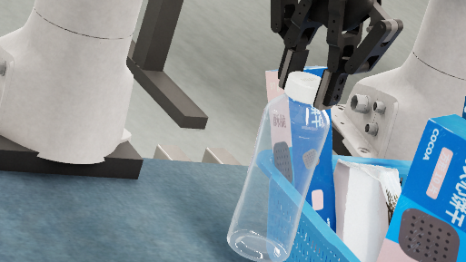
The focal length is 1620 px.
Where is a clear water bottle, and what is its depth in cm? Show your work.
Pixel: (282, 144)
Opposite edges: (252, 260), (301, 102)
Apparent size = √((301 - 252)² + (260 - 102)²) = 165 px
Real size ≈ 15.3 cm
Depth = focal length · real size / apparent size = 1620 · 15.3 / 165 = 150.2 cm
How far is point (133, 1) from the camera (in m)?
1.694
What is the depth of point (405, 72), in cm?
197.0
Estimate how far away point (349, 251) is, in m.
1.507
